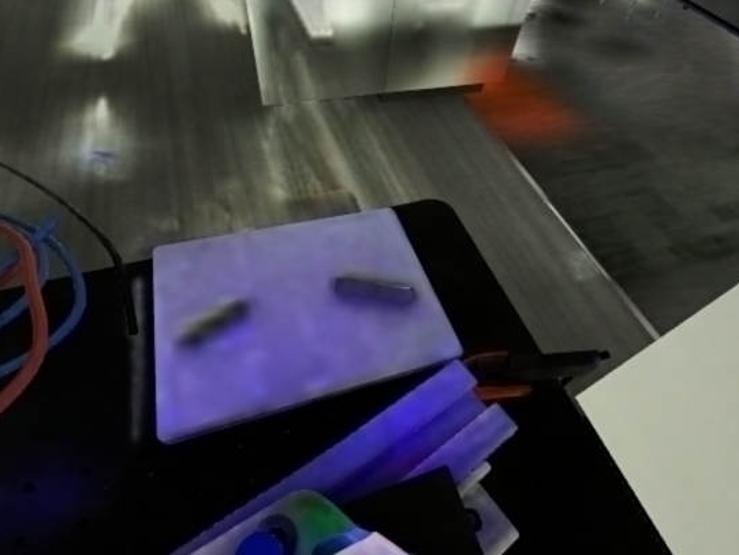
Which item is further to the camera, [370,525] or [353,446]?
[353,446]

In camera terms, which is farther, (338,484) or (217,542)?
(338,484)

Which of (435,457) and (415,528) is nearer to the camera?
(415,528)

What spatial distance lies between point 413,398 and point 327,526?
0.074 metres

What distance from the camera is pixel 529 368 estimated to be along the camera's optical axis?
242 millimetres

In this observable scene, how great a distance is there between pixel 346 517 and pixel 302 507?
0.054 feet

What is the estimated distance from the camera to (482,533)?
0.650 feet

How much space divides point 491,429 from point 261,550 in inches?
4.53

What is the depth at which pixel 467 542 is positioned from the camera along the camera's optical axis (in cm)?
14.7

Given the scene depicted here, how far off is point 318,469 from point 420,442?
53mm

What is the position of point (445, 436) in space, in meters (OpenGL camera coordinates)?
(0.039, -0.083, -0.202)

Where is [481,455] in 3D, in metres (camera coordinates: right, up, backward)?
(0.053, -0.086, -0.187)

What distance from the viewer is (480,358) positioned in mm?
251

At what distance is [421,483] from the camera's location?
0.157 m

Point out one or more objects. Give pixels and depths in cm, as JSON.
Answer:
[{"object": "small dark bar", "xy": [369, 290], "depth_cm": 29.2}]

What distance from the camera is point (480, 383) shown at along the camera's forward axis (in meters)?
0.251

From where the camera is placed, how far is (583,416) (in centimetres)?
106.0

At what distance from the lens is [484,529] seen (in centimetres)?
19.9
